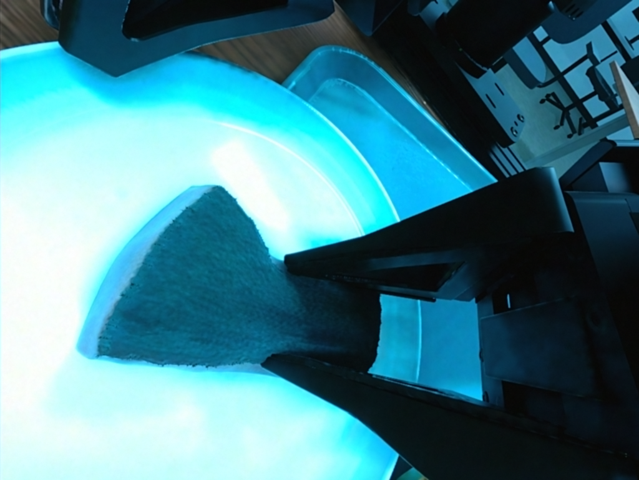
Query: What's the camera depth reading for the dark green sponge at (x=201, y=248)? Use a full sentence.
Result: Seen from the camera, the dark green sponge at (x=201, y=248) lies at a depth of 0.068 m.
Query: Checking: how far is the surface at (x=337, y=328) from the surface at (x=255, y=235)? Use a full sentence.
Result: As the crow flies, the surface at (x=337, y=328) to the surface at (x=255, y=235) is 0.044 m.
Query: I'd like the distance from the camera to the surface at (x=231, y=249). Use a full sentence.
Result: By my estimate, the surface at (x=231, y=249) is 0.073 m from the camera.
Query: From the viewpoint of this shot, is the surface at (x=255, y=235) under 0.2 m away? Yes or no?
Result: Yes
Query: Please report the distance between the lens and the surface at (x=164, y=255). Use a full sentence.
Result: Seen from the camera, the surface at (x=164, y=255) lies at a depth of 0.062 m.
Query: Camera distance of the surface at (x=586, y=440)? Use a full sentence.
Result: The surface at (x=586, y=440) has a depth from the camera of 0.052 m.
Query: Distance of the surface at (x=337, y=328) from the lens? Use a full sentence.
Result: The distance between the camera and the surface at (x=337, y=328) comes out to 0.094 m.
